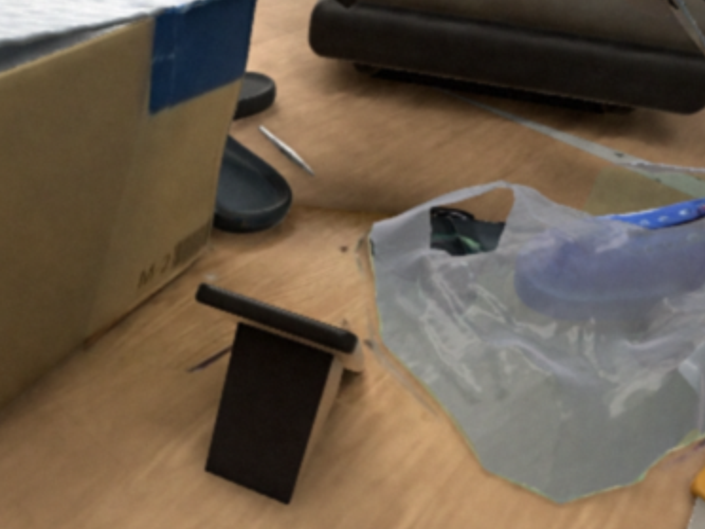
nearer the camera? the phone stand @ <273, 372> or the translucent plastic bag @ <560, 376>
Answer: The phone stand.
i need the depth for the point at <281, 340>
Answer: 316 millimetres.
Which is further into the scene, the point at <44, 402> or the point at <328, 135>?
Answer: The point at <328, 135>.
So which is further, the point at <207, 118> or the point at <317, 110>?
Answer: The point at <317, 110>.
